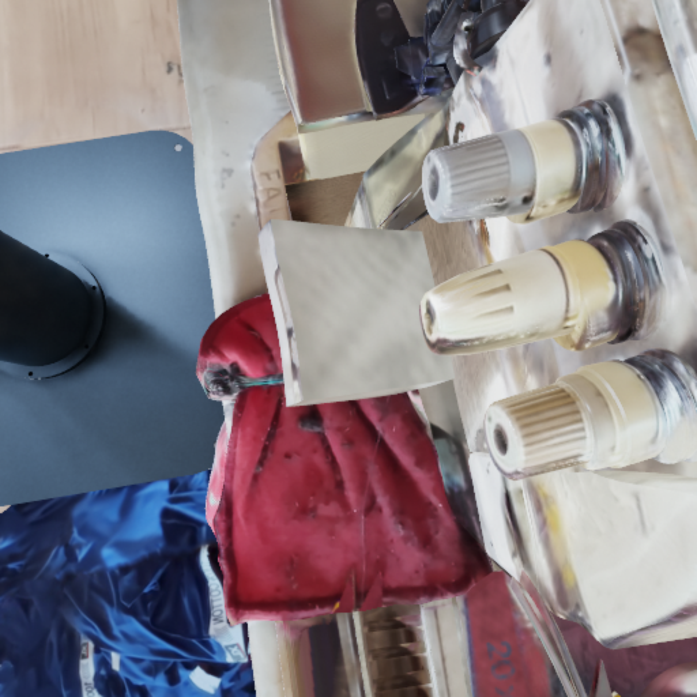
Comparing how far the spot at pixel <418, 336> and the spot at pixel <38, 670> are from the camera, the farther is the spot at pixel <38, 670>.
Comparing how far the spot at pixel <82, 409> and the spot at pixel <317, 242> are from the camera, the farther is the spot at pixel <82, 409>.
The range from the camera to the spot at pixel <361, 105> is 0.238 meters.
The spot at pixel <309, 259> is at a depth of 0.238 meters.
From the viewpoint of this photo, the spot at pixel <345, 256> is 0.246 meters away.
The distance from the spot at pixel <82, 409> to the spot at pixel <38, 670> is 0.416 meters.
The real-world distance between the spot at pixel <309, 259> and the spot at pixel <418, 336> is approximately 0.059 meters.
Taking depth into account, the spot at pixel <317, 242> and the spot at pixel <361, 105> are 0.059 meters apart.
